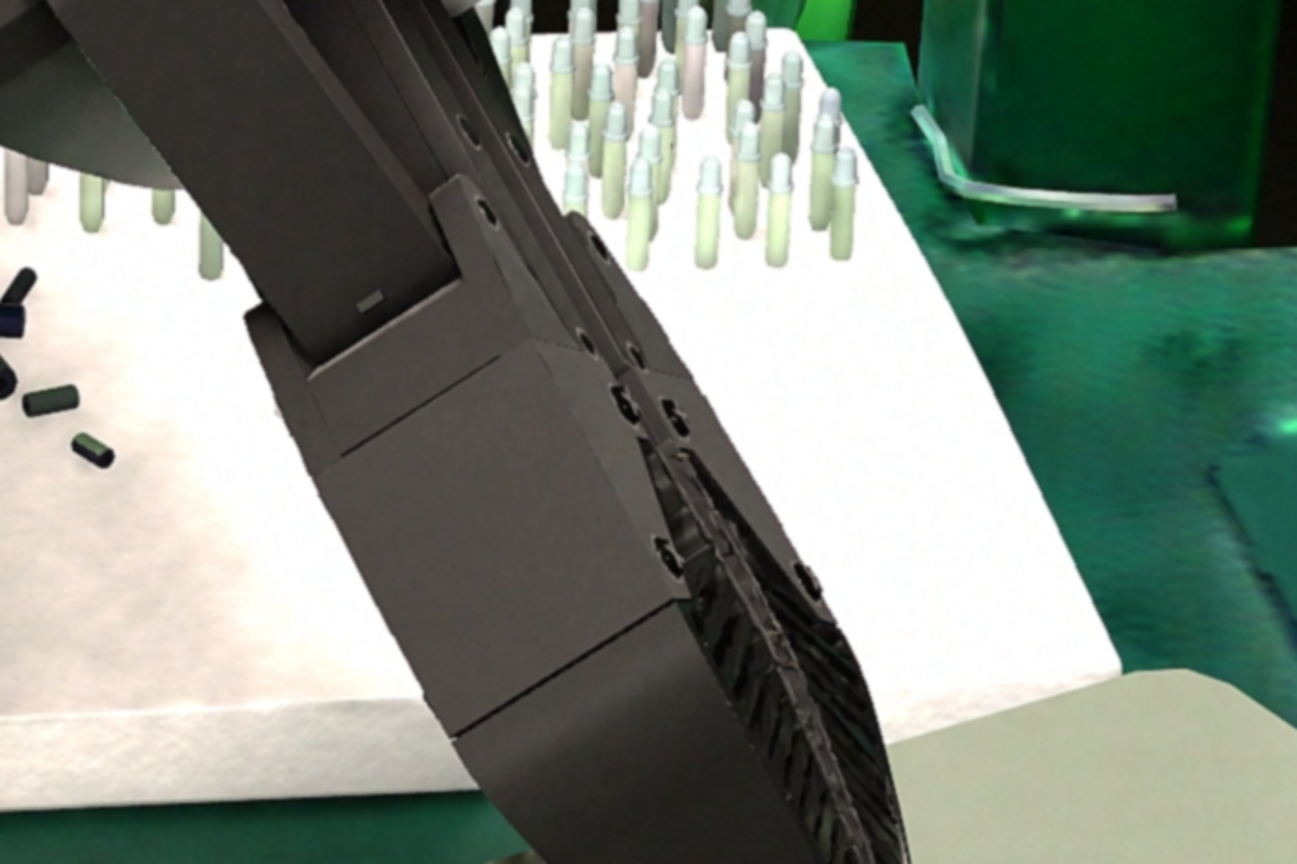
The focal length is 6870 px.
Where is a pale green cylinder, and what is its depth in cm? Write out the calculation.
Position in the image: (712, 203)
Endpoints: (706, 269), (711, 154)
Apparent size = √((711 - 706)² + (269 - 154)²) = 115 px
Actual size ≈ 1.7 cm
Distance from the camera = focal length × actual size / apparent size = 6870 × 1.7 / 115 = 101.6 cm
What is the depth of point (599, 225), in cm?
96.8
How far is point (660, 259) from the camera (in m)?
0.959
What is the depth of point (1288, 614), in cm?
90.0
